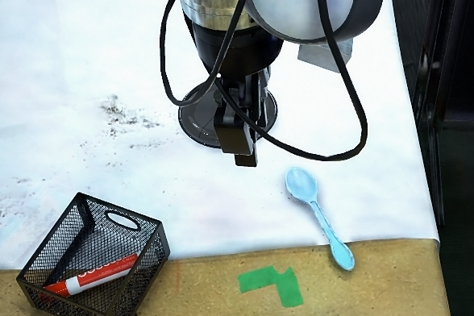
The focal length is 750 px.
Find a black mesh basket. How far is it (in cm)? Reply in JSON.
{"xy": [83, 210], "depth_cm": 79.7}
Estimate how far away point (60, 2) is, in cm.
109.8
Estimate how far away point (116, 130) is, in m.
0.923
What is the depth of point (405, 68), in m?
2.085
